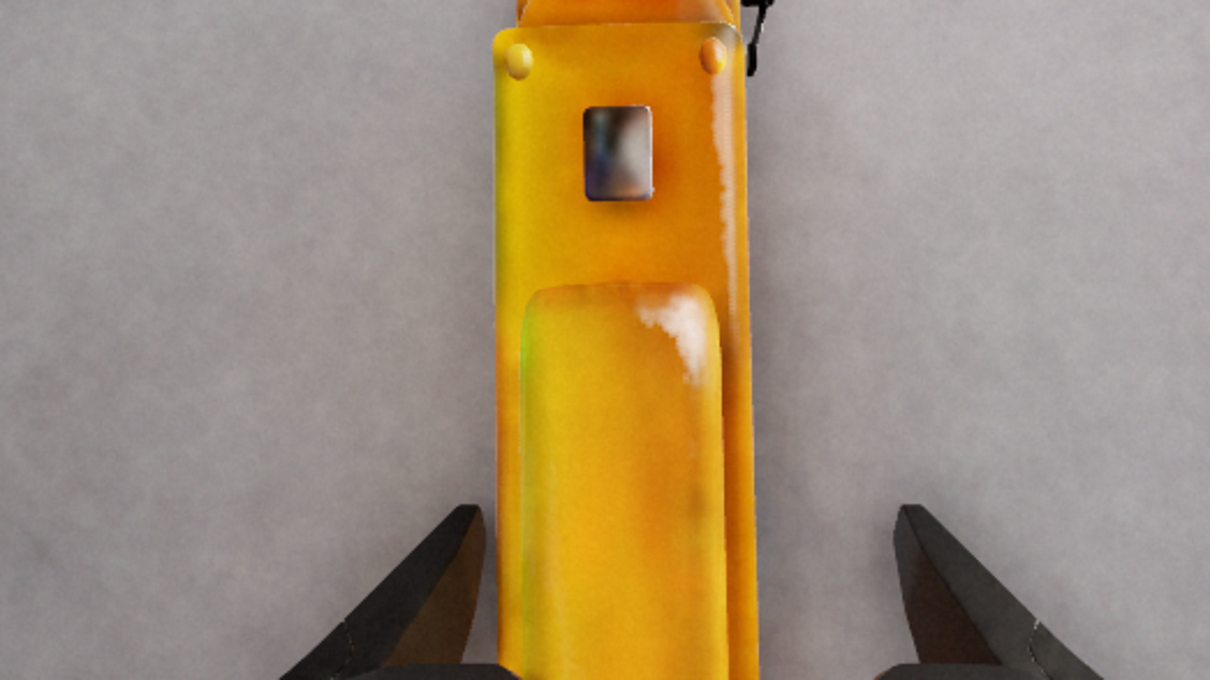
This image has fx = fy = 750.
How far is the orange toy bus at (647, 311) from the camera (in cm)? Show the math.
Physical span ≈ 4.2 cm
Edge pixels: (495, 307), (749, 315)
Apparent span = √((749 - 495)² + (315 - 307)²) = 254 px
Distance from the camera = focal length × physical span / apparent span = 750 × 4.2 / 254 = 12.4 cm
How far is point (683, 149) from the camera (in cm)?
12.3
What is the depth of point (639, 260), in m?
0.12
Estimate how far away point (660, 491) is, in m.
0.12
